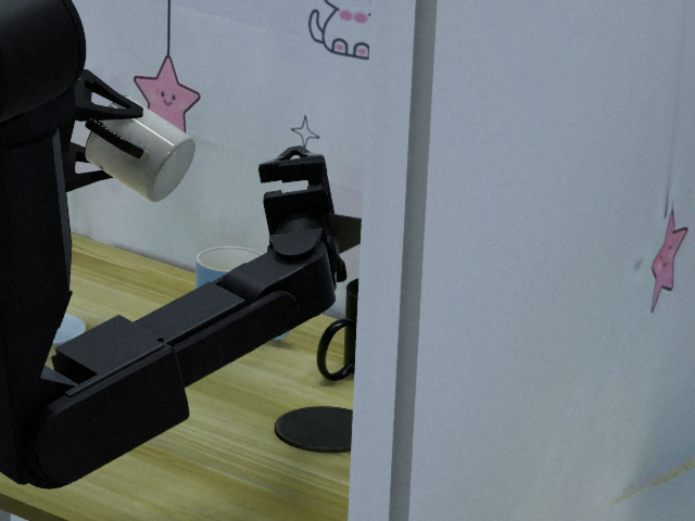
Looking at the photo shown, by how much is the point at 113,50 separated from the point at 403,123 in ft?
3.383

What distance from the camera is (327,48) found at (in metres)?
3.048

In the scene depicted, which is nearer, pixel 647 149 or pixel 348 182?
pixel 647 149

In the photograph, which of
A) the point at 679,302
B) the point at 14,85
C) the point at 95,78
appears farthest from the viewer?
the point at 95,78

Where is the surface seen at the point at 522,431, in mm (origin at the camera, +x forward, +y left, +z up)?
(2580, -169, -165)

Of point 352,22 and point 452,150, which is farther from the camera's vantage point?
point 352,22

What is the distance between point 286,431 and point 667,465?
0.405m

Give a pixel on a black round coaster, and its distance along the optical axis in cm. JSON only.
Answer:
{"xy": [320, 421], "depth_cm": 283.3}

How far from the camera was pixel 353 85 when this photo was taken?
3043mm

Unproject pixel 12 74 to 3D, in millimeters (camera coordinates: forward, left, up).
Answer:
(2261, 284, 158)

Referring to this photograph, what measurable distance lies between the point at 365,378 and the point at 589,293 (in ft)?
1.159

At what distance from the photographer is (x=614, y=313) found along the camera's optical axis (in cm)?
265.7

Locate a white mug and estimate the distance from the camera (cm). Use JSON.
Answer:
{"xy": [156, 170], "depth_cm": 291.8}

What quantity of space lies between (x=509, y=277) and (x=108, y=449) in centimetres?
40.5

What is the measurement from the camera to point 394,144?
2289 millimetres

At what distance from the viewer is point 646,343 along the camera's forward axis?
107.10 inches

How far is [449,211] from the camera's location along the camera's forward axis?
7.812 ft

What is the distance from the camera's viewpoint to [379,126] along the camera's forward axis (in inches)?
89.16

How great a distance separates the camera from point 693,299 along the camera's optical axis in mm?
2767
